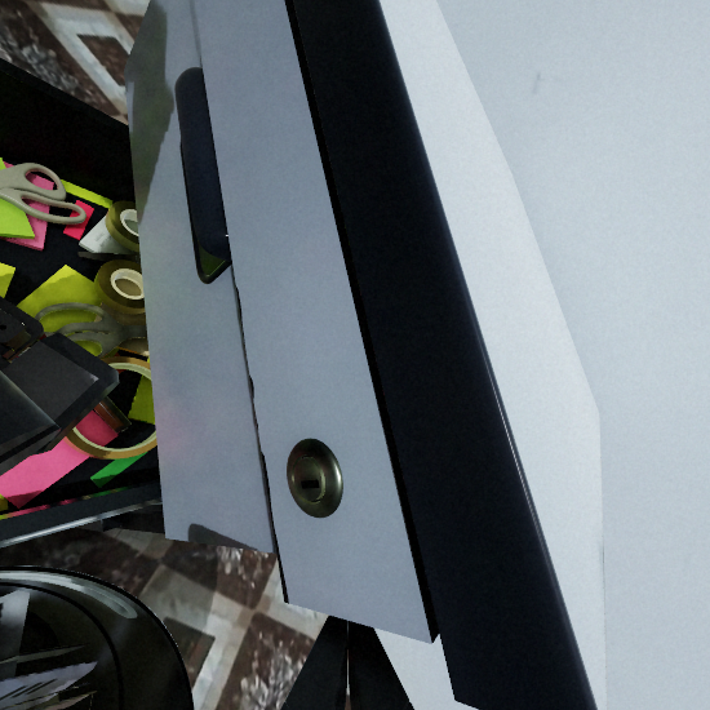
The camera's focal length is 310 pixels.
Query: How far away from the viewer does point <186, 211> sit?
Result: 190 millimeters
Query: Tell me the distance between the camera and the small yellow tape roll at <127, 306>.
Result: 298 millimeters
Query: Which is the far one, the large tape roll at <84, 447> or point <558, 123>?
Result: Point <558, 123>
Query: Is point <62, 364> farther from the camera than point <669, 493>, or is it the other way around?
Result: Point <669, 493>
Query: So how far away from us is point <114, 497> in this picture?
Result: 200 millimeters
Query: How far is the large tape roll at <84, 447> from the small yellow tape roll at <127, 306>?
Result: 133 millimeters
